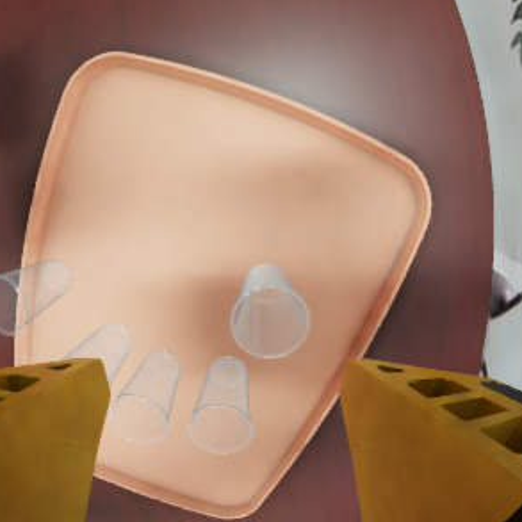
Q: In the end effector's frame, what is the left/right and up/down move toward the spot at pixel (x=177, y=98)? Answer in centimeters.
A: That's 2.7cm left and 8.4cm up.
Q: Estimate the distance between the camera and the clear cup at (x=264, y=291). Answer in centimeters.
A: 18.0cm or so.
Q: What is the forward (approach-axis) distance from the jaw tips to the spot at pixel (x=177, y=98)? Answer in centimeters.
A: Close to 11.5cm.
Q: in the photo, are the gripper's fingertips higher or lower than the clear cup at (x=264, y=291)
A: In the photo, the gripper's fingertips appear lower than the clear cup at (x=264, y=291).
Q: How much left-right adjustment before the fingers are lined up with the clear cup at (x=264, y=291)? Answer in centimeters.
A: 2.0cm right, roughly.
